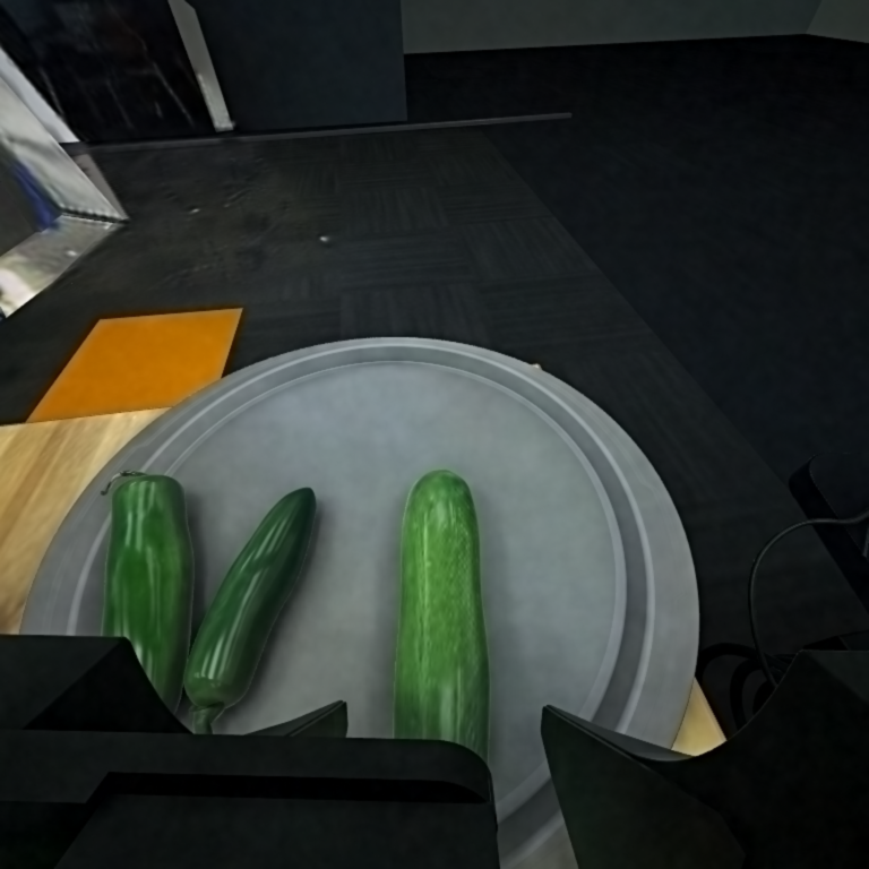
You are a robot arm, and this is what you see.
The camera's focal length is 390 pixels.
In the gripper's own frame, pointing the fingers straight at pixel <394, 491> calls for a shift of 0.031 metres left and 0.026 metres up.
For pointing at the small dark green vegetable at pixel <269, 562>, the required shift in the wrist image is up.
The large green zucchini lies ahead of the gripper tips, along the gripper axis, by 0.032 metres.
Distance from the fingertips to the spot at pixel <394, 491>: 0.134 metres.
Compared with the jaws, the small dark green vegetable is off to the left.
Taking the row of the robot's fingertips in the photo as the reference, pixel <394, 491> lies above it.
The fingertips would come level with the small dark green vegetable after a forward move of 0.064 metres.
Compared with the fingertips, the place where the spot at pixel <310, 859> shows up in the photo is lower.
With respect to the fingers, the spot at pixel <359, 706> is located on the left.
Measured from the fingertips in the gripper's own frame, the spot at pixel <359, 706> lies 0.038 metres left, 0.039 metres down and 0.035 metres forward.
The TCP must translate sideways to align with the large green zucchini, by 0.006 metres left.
